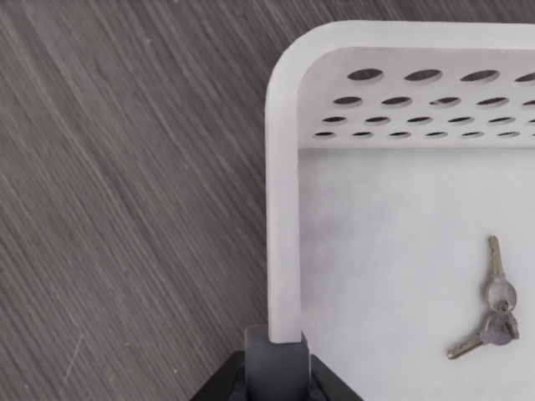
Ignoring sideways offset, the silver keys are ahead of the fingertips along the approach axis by 2.0 inches.
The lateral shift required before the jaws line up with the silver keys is 4.0 inches to the right.
